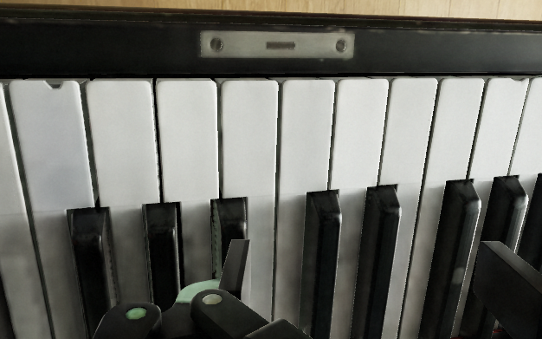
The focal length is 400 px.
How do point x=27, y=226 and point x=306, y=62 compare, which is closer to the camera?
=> point x=27, y=226
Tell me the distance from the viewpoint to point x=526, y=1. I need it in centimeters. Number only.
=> 102.2
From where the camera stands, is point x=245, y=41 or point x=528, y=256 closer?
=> point x=245, y=41
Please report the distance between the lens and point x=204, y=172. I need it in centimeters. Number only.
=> 16.2
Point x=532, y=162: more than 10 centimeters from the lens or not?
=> Yes
